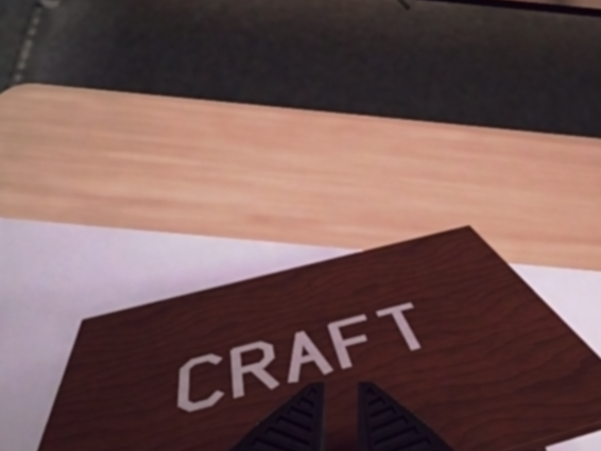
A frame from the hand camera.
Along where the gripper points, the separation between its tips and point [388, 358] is 50 millimetres.
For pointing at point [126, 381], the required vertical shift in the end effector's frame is down.
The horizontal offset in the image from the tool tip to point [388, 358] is 17 millimetres right.
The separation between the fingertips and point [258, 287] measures 119 millimetres.
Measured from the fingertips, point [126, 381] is 104 millimetres away.
